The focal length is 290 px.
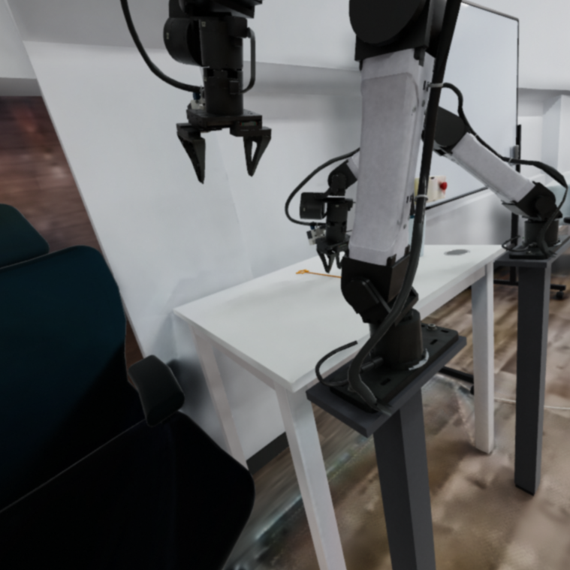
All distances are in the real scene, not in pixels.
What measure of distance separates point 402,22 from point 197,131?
306 mm

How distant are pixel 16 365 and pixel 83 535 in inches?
15.27

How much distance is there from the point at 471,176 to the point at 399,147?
168.5cm

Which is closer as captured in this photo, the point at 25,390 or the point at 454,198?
the point at 25,390

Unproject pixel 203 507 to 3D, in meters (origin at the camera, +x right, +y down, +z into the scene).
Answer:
(-0.155, 0.423, 0.554)

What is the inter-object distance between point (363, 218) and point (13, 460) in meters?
0.92

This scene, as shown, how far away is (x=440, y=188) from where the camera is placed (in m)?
1.26

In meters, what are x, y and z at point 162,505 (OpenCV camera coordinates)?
(-0.238, 0.429, 0.568)

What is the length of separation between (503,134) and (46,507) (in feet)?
8.49

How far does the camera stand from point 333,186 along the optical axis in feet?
2.36

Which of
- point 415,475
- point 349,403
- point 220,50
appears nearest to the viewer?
point 349,403

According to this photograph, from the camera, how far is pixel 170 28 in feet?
1.35

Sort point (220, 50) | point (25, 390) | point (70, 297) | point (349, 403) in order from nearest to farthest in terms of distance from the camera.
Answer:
point (349, 403) → point (220, 50) → point (25, 390) → point (70, 297)

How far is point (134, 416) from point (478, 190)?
192.9 cm

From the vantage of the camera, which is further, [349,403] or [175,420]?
[175,420]

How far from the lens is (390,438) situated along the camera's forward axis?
0.40 m

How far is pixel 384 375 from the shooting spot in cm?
35.1

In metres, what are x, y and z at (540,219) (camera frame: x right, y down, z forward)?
(0.579, -0.148, 0.662)

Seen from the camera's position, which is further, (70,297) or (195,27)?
(70,297)

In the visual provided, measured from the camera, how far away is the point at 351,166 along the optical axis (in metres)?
0.72

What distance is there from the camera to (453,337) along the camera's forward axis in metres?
0.40

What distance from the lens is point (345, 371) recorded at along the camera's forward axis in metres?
0.38

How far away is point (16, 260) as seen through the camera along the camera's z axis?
28.54 inches
